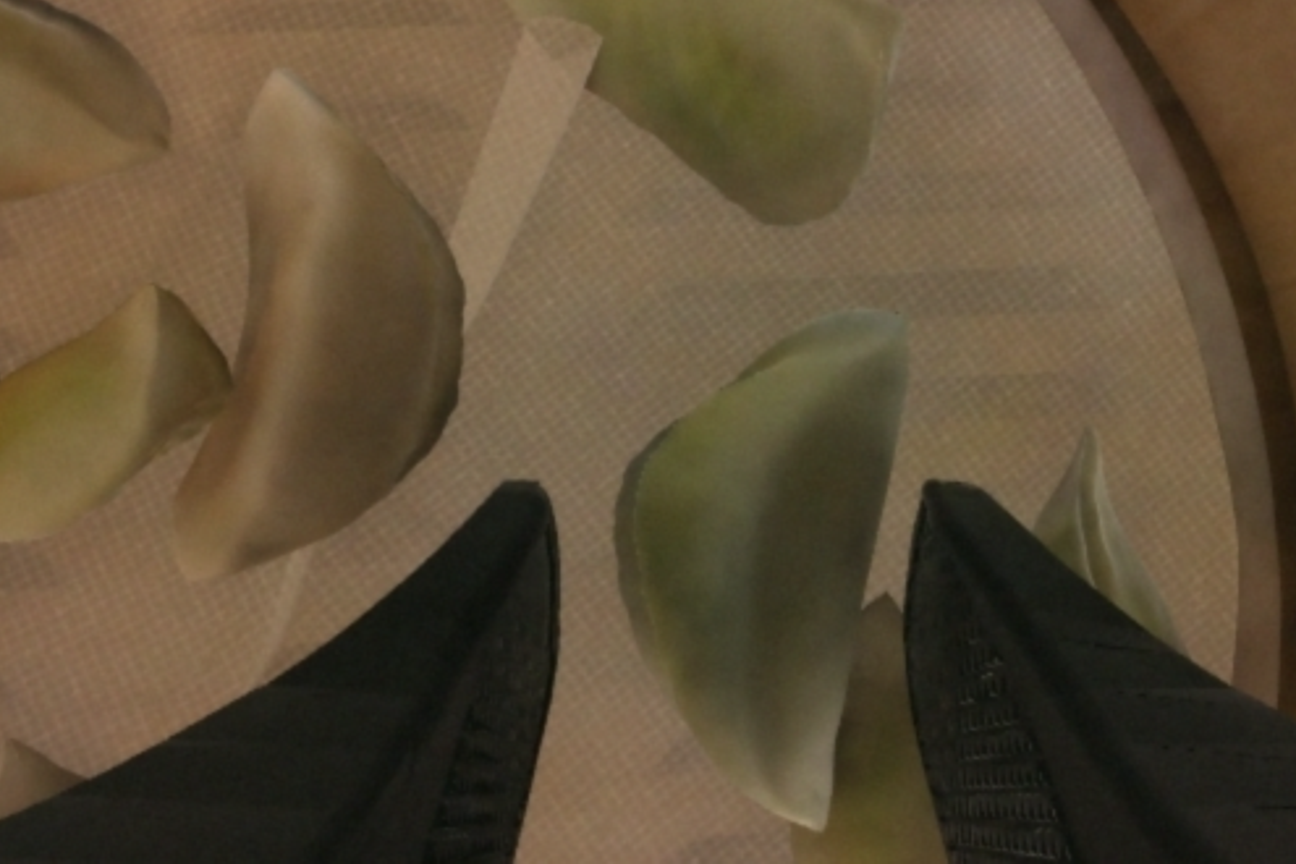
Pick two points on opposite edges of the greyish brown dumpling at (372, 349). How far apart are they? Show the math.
Real size ≈ 2.5 cm
Edges: (243, 325), (460, 366)
Size in the image = √((460 − 243)² + (366 − 325)²) = 221 px
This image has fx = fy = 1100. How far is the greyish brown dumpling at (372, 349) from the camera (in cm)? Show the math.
Depth = focal length × real size / size in the image = 1100 × 2.5 / 221 = 12.4 cm
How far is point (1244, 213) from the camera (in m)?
0.147
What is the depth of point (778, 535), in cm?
11.3
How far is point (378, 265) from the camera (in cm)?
12.5
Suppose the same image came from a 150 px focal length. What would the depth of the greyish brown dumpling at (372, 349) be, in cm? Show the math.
Depth = focal length × real size / size in the image = 150 × 2.5 / 221 = 1.7 cm
